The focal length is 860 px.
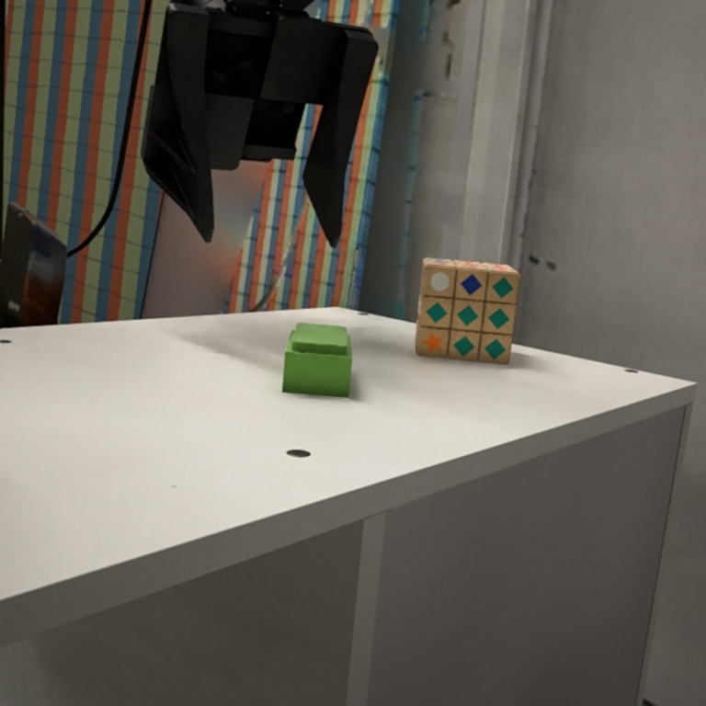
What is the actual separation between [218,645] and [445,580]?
0.10 meters

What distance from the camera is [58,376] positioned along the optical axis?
0.39m

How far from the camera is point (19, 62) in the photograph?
54.43 inches

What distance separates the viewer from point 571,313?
3.036ft

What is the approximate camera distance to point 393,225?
105.4 centimetres

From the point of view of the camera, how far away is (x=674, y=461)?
1.690 feet

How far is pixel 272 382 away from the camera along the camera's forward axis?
1.373ft

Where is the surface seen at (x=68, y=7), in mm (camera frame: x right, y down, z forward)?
(-434, -527, 1305)

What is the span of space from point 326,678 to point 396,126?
0.83 metres

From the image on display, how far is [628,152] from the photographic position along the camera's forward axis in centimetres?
87.2

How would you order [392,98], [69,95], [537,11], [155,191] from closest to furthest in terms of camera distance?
[537,11], [392,98], [155,191], [69,95]

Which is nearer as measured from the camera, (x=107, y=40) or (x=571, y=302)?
(x=571, y=302)

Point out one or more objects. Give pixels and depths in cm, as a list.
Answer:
- puzzle cube (482, 330): 51.5 cm
- green building block (303, 373): 39.9 cm

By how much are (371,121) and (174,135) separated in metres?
0.51

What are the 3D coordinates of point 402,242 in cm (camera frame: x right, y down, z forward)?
(6.0, -13.6, 104.9)

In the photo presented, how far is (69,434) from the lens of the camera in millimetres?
310

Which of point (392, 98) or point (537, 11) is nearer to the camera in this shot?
point (537, 11)

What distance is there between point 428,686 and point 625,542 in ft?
0.61
